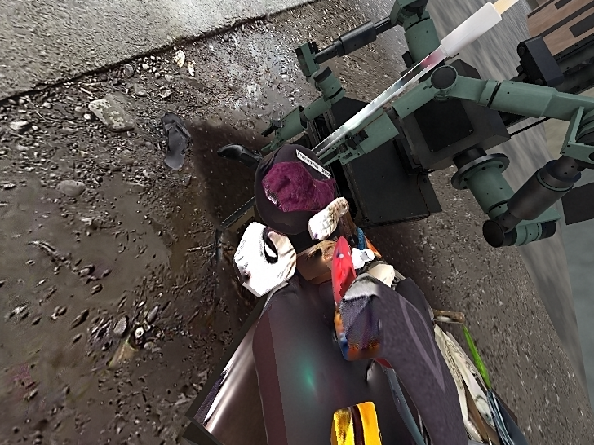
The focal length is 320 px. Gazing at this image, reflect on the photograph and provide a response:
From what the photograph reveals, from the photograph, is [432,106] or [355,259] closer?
[355,259]

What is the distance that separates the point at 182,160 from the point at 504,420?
46.06 inches

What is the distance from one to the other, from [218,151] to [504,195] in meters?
0.945

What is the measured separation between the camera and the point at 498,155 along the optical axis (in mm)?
1026

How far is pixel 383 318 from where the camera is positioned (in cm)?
47.0

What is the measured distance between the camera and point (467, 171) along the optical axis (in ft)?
3.463

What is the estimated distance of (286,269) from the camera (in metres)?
0.610

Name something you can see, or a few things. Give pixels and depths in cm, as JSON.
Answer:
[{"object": "yellow block", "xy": [351, 423], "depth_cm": 37.5}, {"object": "thin grey-blue panel", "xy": [392, 381], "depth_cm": 57.2}, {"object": "dark grey flip flop", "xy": [177, 152], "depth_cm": 110.6}, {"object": "purple cloth", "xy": [315, 194], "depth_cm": 67.9}, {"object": "black shoe", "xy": [246, 158], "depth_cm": 132.1}]

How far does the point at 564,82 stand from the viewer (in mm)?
1106

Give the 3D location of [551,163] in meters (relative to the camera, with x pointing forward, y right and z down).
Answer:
(0.770, 0.559, -0.134)

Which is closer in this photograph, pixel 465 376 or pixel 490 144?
pixel 465 376

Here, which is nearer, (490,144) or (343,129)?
(343,129)

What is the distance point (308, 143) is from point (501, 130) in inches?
26.17

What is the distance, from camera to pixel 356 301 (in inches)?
18.26

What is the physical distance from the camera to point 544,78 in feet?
3.004

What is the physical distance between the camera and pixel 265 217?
698mm

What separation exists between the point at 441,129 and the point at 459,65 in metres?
0.195

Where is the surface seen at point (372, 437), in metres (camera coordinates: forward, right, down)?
(0.383, 0.085, 0.247)
